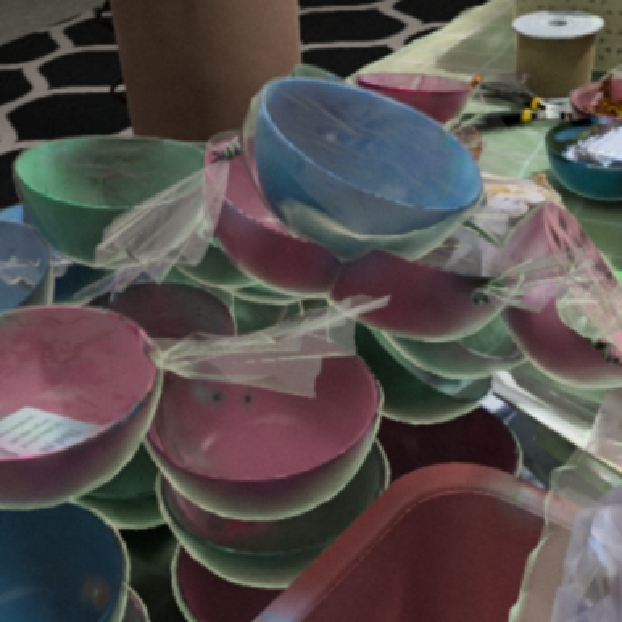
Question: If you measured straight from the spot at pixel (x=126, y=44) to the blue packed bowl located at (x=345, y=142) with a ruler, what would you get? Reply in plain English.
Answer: The real-world distance between the spot at pixel (x=126, y=44) and the blue packed bowl located at (x=345, y=142) is approximately 603 mm.

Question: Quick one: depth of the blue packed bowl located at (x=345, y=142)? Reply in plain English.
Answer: The distance from the camera to the blue packed bowl located at (x=345, y=142) is 309 mm.

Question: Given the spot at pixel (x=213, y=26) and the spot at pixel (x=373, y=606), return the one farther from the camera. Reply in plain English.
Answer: Ranking the spot at pixel (x=213, y=26) and the spot at pixel (x=373, y=606) by depth, the farther comes out as the spot at pixel (x=213, y=26).

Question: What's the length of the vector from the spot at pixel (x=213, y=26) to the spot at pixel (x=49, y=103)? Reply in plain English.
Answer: The segment joining the spot at pixel (x=213, y=26) and the spot at pixel (x=49, y=103) has a length of 1288 mm.

